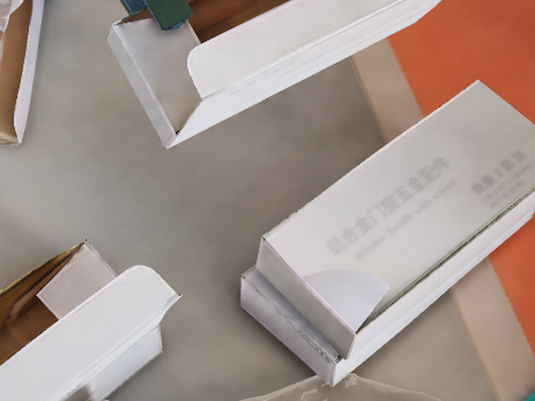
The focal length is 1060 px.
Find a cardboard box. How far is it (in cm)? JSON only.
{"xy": [413, 245], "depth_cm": 71.8}
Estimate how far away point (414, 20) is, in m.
0.80
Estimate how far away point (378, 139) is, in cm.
88.1
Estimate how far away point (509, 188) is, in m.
0.74
